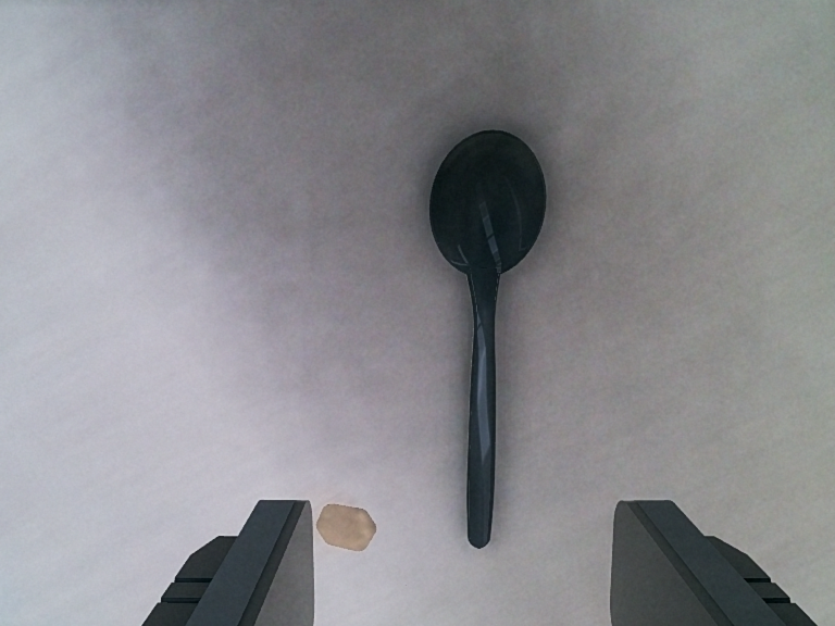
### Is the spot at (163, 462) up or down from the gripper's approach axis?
Down

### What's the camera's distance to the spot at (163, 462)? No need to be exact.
19 cm

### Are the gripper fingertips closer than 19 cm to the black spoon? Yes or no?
Yes

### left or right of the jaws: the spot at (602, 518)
Right

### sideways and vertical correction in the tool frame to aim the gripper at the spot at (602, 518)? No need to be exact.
5 cm to the right; 4 cm down

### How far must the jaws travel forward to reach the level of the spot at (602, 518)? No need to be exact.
10 cm

